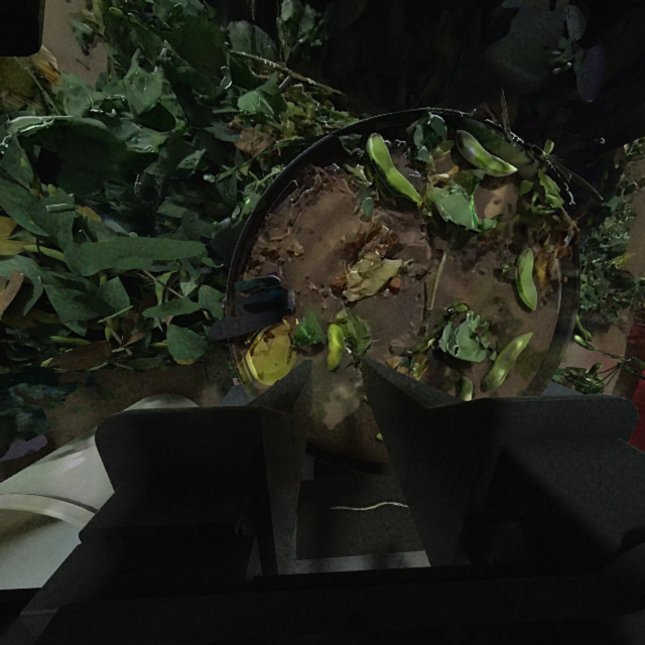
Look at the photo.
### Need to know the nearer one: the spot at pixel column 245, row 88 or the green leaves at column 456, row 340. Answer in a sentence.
The green leaves at column 456, row 340 are closer to the camera.

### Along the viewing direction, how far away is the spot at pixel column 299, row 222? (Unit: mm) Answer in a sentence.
The camera is 139 millimetres from the spot at pixel column 299, row 222.

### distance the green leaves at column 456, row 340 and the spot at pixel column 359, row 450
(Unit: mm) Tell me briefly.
Somewhere around 123 millimetres.

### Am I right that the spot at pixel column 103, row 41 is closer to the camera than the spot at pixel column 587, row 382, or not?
Yes

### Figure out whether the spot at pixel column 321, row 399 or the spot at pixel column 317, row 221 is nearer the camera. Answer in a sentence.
It's the spot at pixel column 317, row 221.

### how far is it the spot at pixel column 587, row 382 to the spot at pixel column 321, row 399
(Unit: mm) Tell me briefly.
Best guess: 728 millimetres.

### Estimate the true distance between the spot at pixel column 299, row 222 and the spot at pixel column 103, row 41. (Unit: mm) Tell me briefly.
About 599 millimetres, straight-line.

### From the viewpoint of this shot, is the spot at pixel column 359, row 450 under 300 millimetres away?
Yes

